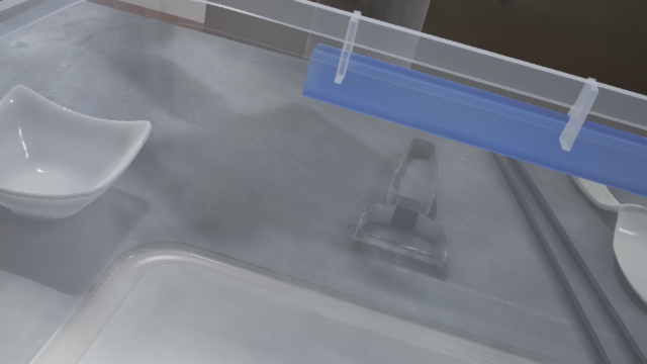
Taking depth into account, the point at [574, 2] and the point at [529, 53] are 0.18 m apart.
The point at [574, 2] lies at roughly 1.73 m from the camera.
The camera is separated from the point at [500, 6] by 1.76 m.
